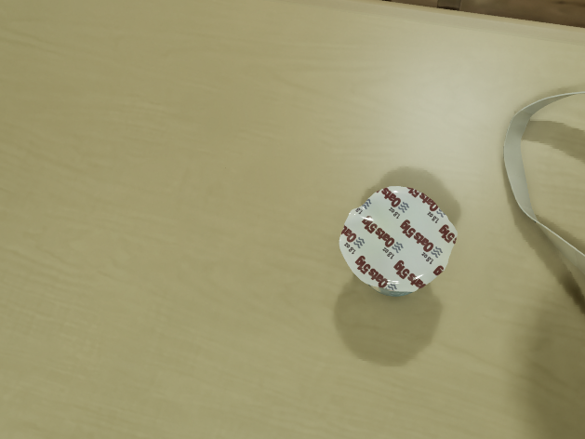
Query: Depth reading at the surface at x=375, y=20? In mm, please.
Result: 694 millimetres
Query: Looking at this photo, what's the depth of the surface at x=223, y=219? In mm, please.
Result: 644 millimetres
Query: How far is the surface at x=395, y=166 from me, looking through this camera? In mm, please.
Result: 631 millimetres
